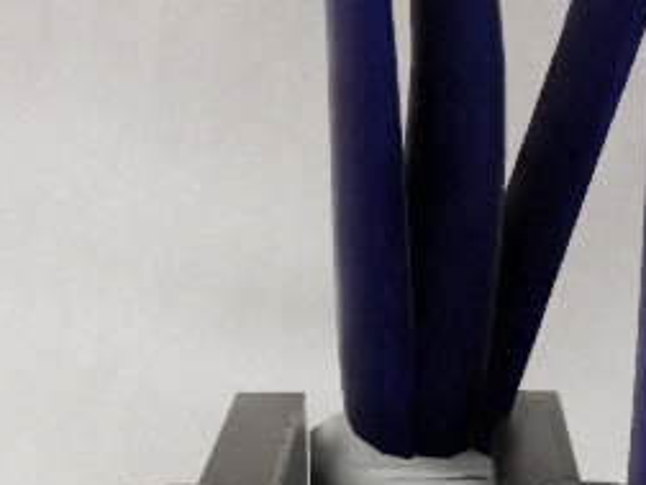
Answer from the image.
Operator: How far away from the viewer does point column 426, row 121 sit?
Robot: 16.5 cm or so.
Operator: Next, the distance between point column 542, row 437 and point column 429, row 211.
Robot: Around 2.6 cm.
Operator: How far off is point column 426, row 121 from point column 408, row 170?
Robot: 0.6 cm
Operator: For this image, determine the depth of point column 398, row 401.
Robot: Estimated at 16.3 cm.
